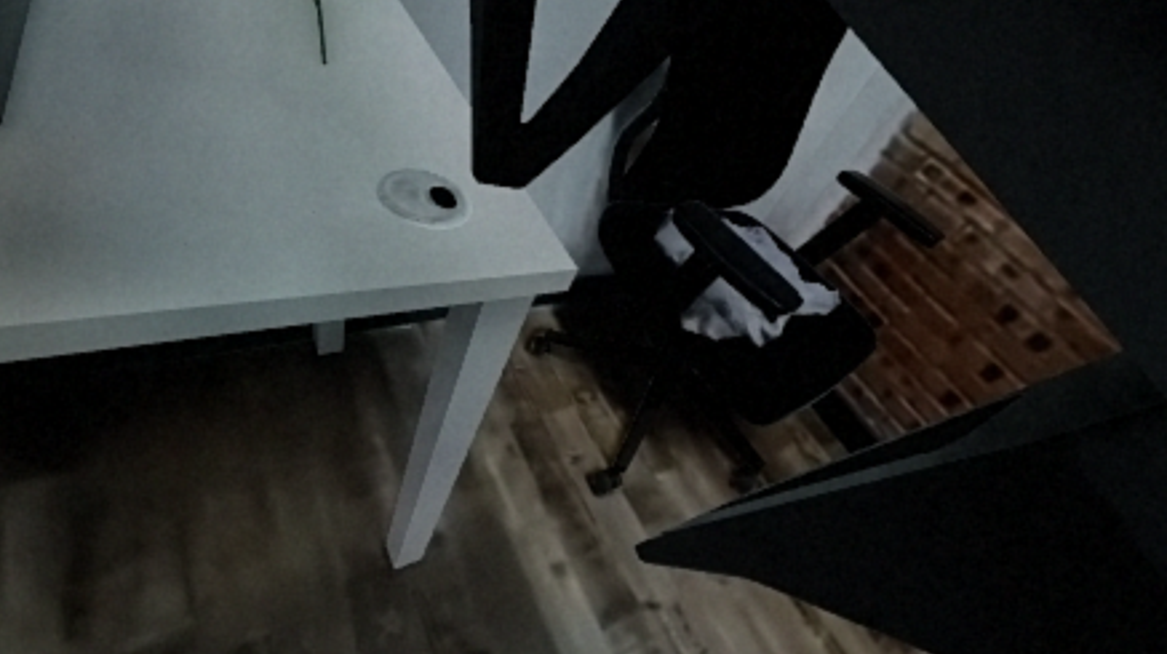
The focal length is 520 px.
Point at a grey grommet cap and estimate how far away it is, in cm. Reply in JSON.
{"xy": [401, 193], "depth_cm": 38.5}
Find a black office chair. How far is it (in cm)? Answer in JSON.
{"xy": [746, 124], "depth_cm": 105.7}
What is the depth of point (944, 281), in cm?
130.2
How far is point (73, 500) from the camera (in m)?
0.82
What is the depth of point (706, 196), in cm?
122.3
